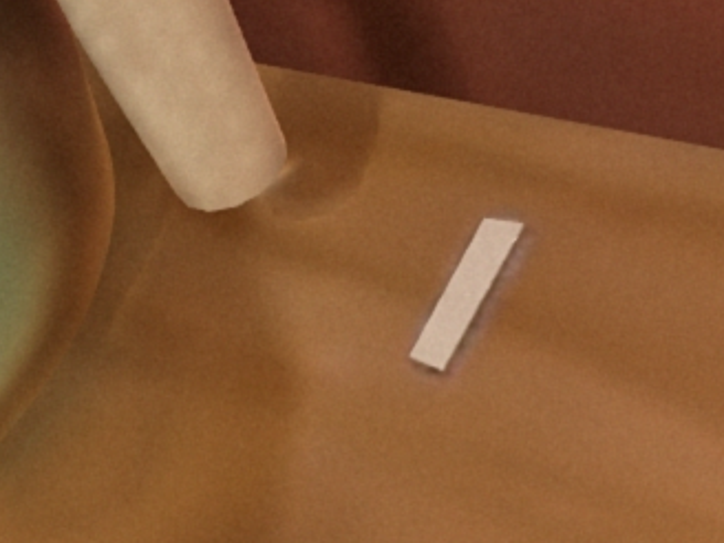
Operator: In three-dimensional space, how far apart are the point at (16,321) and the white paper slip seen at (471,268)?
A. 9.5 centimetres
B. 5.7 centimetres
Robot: A. 9.5 centimetres
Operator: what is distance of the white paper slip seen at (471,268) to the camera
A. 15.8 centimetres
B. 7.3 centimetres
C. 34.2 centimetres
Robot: C. 34.2 centimetres
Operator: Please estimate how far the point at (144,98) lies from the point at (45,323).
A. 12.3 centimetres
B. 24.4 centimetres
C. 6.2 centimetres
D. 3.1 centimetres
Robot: C. 6.2 centimetres
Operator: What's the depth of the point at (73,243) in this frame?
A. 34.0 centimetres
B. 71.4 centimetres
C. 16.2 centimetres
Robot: A. 34.0 centimetres
